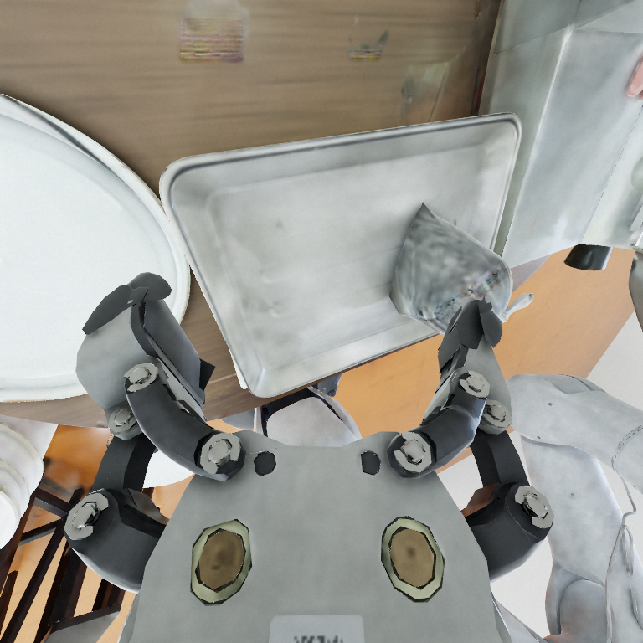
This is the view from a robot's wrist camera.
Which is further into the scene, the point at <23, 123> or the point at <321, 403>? The point at <321, 403>.
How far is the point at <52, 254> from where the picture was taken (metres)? 0.258 m.
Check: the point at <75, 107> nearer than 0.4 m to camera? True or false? True.
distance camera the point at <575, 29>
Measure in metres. 0.244 m.
